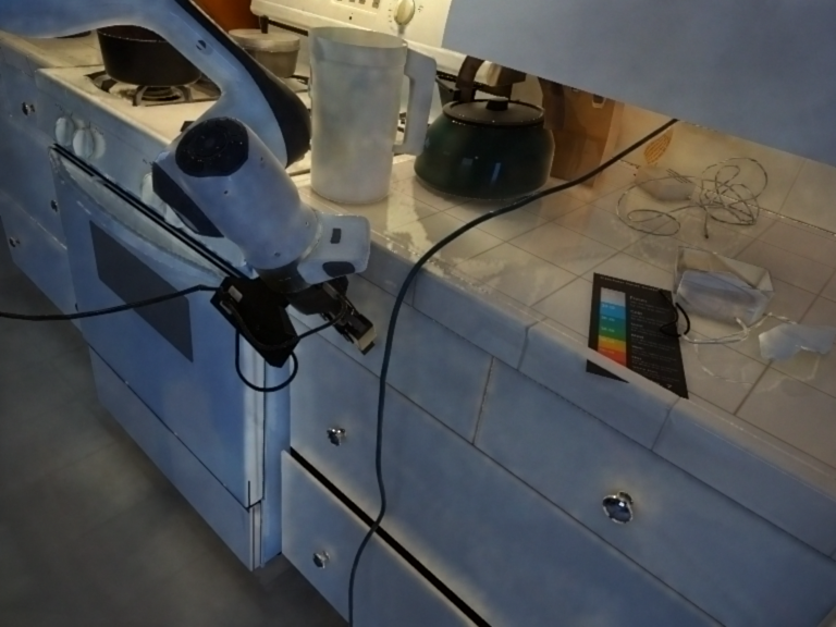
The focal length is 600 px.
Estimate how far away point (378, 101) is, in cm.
76.8
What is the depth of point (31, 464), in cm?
152.2
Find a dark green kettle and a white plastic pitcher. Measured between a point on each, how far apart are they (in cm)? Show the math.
Dark green kettle: pixel (467, 135), depth: about 86.4 cm
White plastic pitcher: pixel (371, 109), depth: about 76.9 cm
Gap across the image: about 13.0 cm
Depth gap = 86.4 - 76.9 = 9.5 cm
Distance = sqrt(gap across the image^2 + depth gap^2) = sqrt(13.0^2 + 9.5^2) = 16.1 cm
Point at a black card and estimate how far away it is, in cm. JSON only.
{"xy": [636, 347], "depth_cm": 62.2}
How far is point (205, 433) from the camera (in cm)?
118.6
